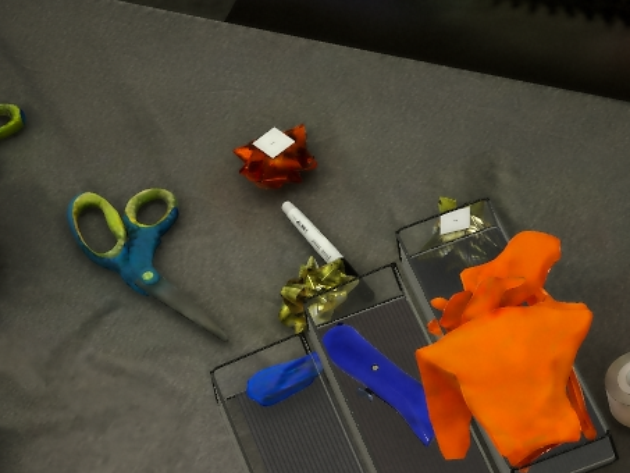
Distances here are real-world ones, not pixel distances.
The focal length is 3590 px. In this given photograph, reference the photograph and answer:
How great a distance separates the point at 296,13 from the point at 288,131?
1.797ft

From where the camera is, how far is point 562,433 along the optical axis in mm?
2378

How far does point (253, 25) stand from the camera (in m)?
3.302

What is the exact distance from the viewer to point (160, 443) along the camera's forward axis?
259.7 cm

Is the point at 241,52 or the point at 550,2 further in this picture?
the point at 550,2

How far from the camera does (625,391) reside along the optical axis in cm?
250.5

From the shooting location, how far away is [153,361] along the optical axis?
2657mm

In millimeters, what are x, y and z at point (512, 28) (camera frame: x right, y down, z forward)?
(177, -186, 3224)

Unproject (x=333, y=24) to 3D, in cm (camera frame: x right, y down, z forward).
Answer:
(1.6, -19.3, 328.0)

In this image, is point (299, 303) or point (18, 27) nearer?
point (299, 303)

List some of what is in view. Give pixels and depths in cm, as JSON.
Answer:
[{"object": "clear tape roll", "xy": [622, 376], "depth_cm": 251.6}, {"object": "scissors", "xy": [149, 280], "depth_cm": 270.4}, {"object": "orange cloth", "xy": [480, 349], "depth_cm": 240.7}, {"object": "red bow", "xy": [287, 155], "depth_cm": 274.7}]

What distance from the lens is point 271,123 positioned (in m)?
2.816

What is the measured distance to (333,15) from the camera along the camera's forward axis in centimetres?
328.8

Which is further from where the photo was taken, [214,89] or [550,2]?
[550,2]

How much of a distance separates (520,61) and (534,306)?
0.797m

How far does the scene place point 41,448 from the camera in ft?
8.589

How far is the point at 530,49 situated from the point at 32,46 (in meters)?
0.495

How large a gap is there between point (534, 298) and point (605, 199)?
0.224m
